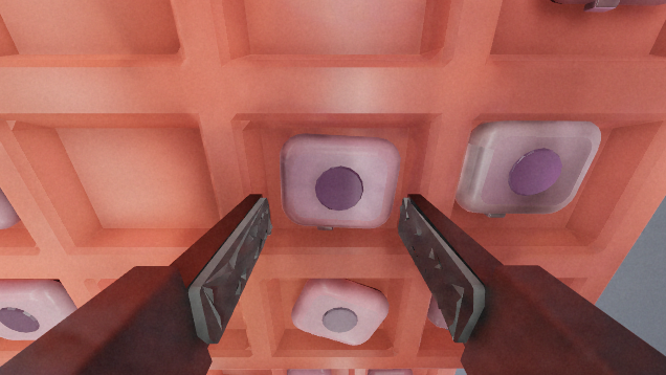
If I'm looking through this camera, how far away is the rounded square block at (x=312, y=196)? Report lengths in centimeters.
7.7

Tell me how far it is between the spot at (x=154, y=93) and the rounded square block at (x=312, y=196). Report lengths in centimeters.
6.0

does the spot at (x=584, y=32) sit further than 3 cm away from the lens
yes

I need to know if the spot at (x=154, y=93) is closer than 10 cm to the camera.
yes

